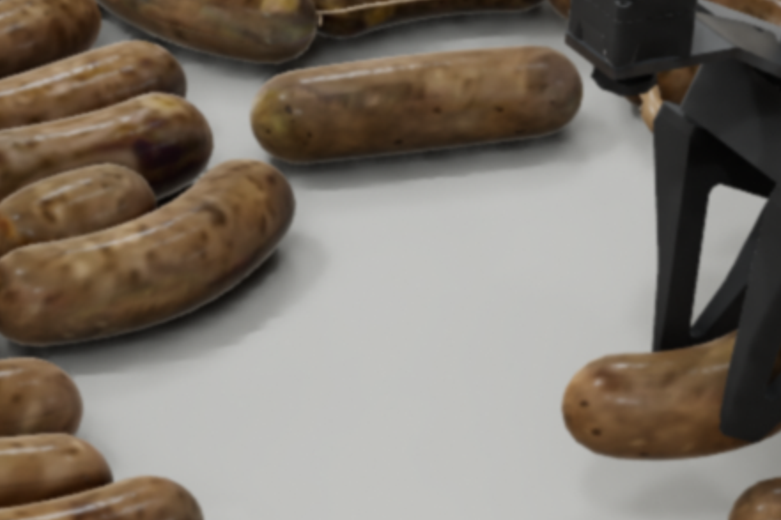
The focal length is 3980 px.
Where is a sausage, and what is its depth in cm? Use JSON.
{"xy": [633, 414], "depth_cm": 110.5}
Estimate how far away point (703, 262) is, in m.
1.282
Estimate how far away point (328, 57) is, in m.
1.388
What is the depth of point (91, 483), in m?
1.121
